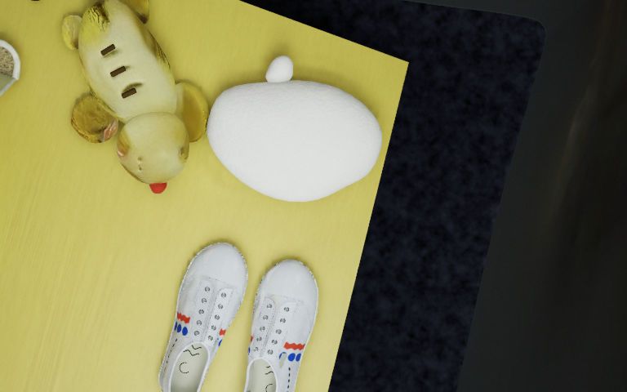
What's the length of the vector from the yellow-brown animal toy at x=135, y=55 to the white shoe at x=222, y=290? Tell me briefly.
Close to 1.2 ft.
What's the distance to the yellow-brown animal toy at x=135, y=55 from the camera position? Tell me briefly.
Roughly 4.8 ft.
Tell me the distance from the viewpoint to the white shoe at x=222, y=290. Answer in a sentence.
The camera is 4.8 ft from the white shoe at x=222, y=290.
is the point at x=353, y=359 further away than 10 ft from cam
Yes or no?
No.
Compute the depth of the point at x=222, y=322 in camera coordinates. Tell me briefly.
Roughly 4.8 ft.
Estimate how far from the lens the point at x=203, y=330 is. Answer in a sentence.
Its depth is about 4.7 ft.
The point at x=235, y=121: more than 2 ft from the lens or not? Yes or no?
Yes.
